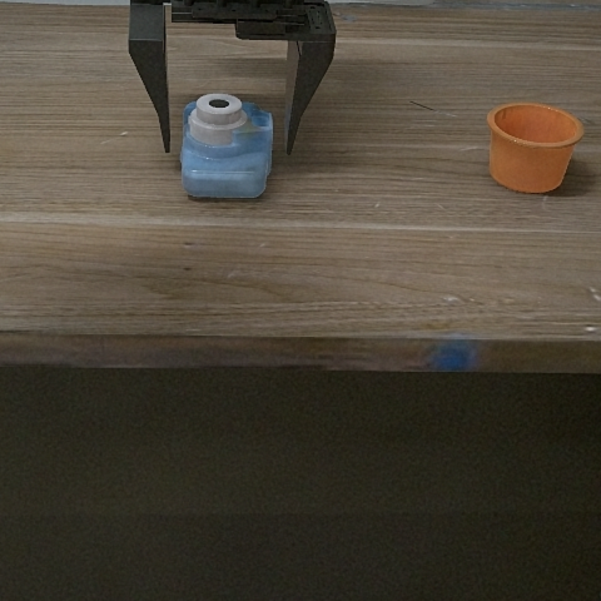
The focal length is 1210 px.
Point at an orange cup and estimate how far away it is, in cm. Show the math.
Location: (542, 144)
Opposite edges: (489, 147), (574, 147)
Apparent span = 574 - 489 = 85 px
True span ≈ 5.3 cm
Depth = focal length × true span / apparent span = 1210 × 5.3 / 85 = 75.4 cm
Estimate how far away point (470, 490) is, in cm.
180.9
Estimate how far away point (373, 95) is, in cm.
88.8
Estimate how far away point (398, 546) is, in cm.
170.7
